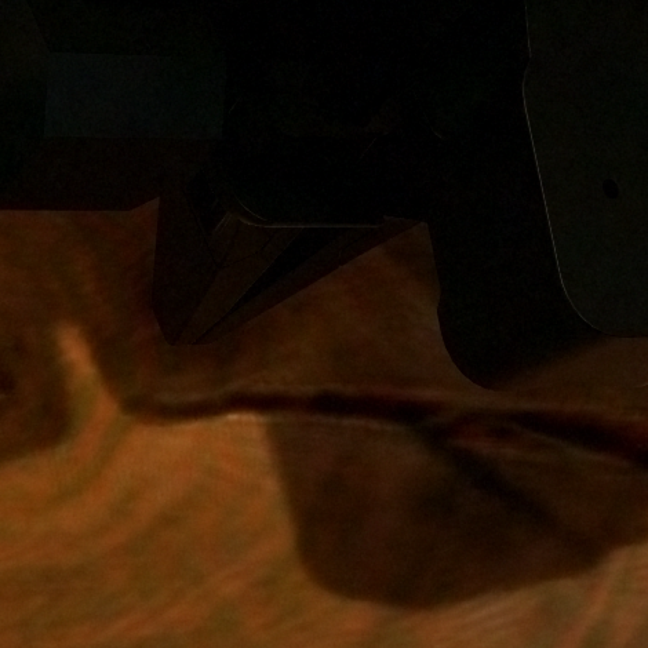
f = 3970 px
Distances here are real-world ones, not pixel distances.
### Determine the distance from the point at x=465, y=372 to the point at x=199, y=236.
8.8 centimetres

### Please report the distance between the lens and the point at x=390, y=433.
73.5 centimetres

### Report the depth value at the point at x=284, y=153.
65.7 centimetres

